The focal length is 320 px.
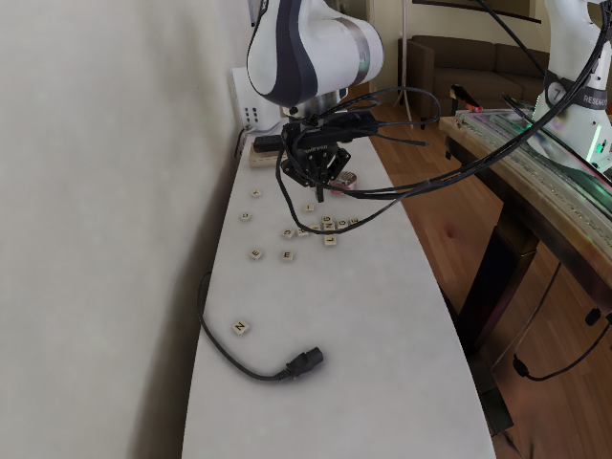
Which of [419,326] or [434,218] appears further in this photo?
[434,218]

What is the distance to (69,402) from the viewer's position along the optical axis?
22.5 centimetres

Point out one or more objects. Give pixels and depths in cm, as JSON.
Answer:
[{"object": "black power cable", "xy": [306, 359], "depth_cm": 36.0}]

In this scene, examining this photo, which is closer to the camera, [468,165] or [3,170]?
[3,170]

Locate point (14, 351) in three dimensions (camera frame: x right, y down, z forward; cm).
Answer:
(-24.7, 10.4, 17.4)

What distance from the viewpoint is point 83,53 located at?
0.27 m

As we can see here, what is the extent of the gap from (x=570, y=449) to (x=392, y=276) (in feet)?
3.16

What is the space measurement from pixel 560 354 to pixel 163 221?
1338 mm

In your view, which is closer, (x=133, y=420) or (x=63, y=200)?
(x=63, y=200)

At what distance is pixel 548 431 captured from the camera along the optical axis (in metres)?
0.66

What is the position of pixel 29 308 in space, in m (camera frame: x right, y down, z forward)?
(-0.248, 0.071, 0.202)

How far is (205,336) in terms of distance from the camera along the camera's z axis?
0.42 m

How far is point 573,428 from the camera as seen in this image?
636mm

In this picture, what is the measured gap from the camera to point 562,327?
3.078 feet

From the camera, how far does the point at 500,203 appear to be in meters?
1.58

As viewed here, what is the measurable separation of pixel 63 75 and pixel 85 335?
0.933 ft

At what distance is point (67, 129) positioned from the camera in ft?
0.86

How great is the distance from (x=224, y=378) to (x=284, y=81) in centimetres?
36.0
